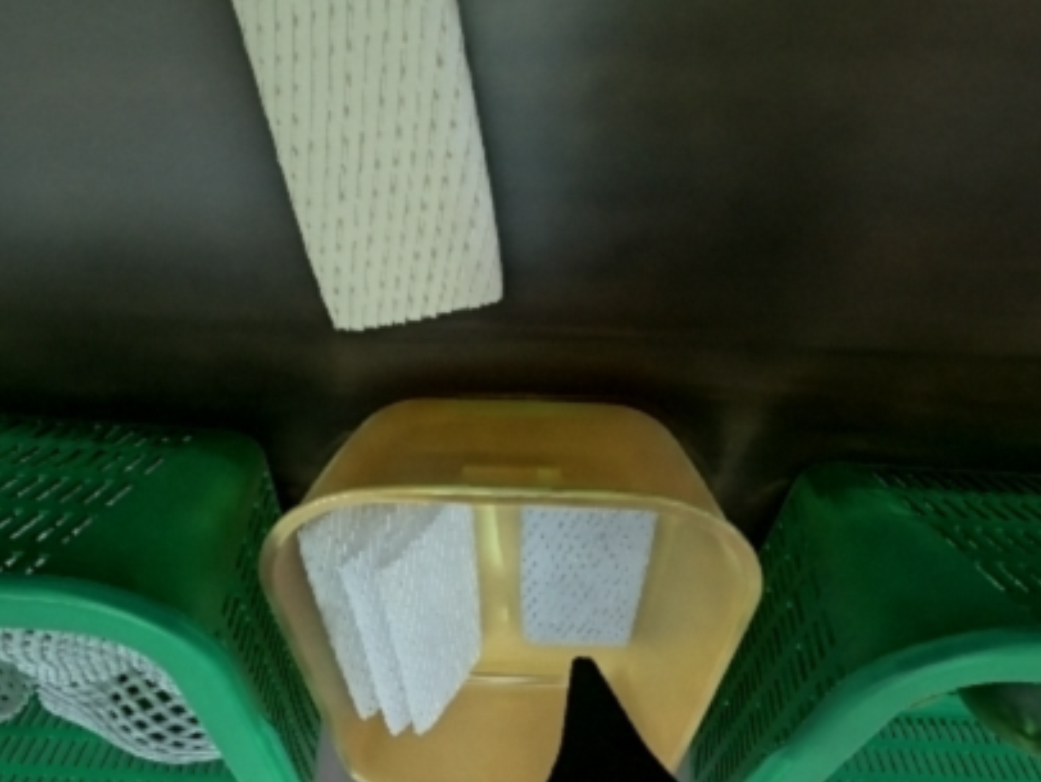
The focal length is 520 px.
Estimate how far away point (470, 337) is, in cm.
19.0
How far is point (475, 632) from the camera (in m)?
0.28
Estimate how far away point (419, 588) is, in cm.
20.4
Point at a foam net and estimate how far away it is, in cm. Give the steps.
Location: (324, 57)
Edge pixels: (269, 118), (471, 82)
Span in pixels = √((471 − 269)² + (118 − 82)²) = 205 px
Actual span ≈ 5.6 cm
Depth = focal length × actual span ÷ span in pixels = 520 × 5.6 ÷ 205 = 14.2 cm
